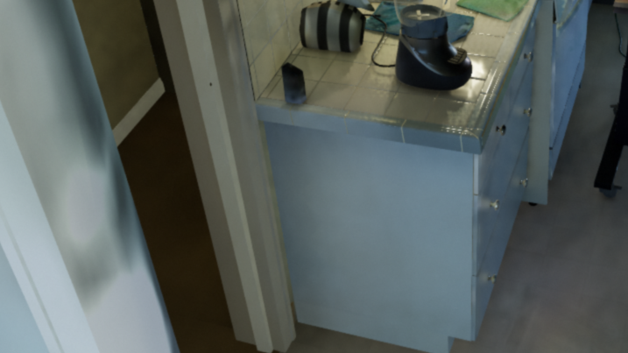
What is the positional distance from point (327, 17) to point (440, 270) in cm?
79.2

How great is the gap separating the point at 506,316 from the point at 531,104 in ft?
2.34

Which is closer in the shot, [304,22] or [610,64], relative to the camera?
[304,22]

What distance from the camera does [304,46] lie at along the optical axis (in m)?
2.66

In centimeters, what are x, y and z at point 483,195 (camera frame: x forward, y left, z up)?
(247.1, -45.8, -5.2)

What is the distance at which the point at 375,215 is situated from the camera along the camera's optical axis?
261.3cm

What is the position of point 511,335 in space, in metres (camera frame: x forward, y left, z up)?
(2.936, -0.635, -0.511)

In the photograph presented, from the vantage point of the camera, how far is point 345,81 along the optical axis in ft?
8.23

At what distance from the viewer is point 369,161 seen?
2488 millimetres

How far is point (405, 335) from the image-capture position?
2.91 m

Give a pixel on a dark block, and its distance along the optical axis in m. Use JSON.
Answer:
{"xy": [291, 77], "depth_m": 2.399}

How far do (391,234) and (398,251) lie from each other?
69mm

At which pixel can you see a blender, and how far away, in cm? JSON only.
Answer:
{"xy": [419, 64], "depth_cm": 239.3}

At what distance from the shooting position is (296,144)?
2.55 meters

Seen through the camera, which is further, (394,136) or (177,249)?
(177,249)

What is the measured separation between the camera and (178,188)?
12.053 ft

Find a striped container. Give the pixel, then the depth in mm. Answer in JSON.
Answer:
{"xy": [340, 16], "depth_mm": 2544}

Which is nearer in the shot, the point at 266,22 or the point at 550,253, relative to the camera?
the point at 266,22

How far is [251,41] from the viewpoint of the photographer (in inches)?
94.14

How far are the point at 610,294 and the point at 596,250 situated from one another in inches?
8.31
